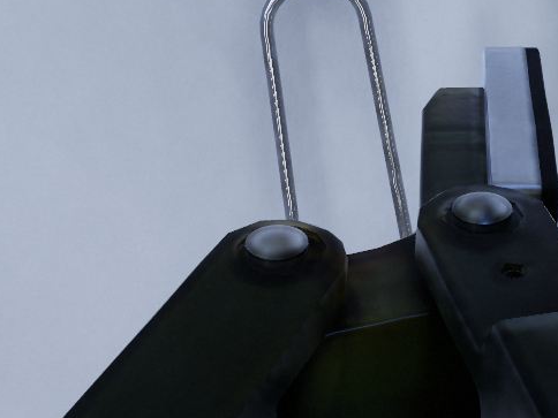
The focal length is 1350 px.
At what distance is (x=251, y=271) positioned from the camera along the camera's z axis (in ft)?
0.378

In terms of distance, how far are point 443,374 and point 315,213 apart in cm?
12.4

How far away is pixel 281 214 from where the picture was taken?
0.803 ft

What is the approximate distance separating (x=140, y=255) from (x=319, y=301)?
14.1cm

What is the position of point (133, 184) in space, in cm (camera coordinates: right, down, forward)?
(-2.6, -0.4, 24.5)

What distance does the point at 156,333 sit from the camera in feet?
0.355

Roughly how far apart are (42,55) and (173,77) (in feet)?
0.076

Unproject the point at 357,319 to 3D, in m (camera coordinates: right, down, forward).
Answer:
(0.007, 0.010, 0.117)

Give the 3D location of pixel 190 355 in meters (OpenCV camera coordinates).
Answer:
(-0.007, 0.011, 0.106)

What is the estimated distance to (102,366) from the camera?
0.845 ft

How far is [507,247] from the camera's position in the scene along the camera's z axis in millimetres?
116

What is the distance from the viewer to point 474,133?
0.146m

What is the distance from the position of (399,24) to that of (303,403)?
125 millimetres

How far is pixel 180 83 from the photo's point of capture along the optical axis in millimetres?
238

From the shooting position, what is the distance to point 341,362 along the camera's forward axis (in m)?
0.118

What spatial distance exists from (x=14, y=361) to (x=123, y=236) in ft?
0.111

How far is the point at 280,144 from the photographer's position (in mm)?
215
